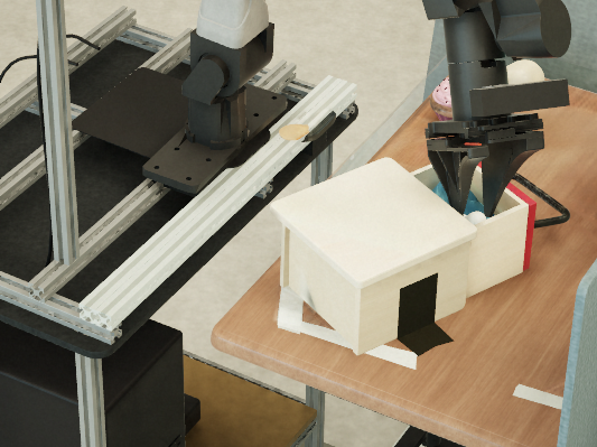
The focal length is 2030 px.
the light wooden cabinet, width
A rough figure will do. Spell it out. nineteen centimetres
